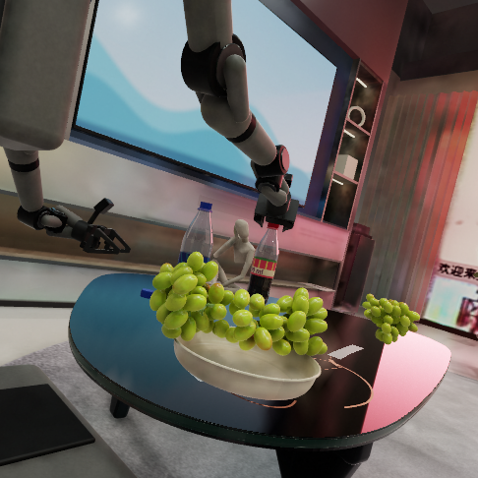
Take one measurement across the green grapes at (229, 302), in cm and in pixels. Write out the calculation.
True size: about 24.4 cm
Opposite edges: (155, 290), (325, 318)
Apparent size = sqrt((325 - 155)^2 + (318 - 290)^2) = 172 px
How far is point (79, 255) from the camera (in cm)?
229.6
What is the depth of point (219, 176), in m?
2.504
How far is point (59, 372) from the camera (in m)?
1.243
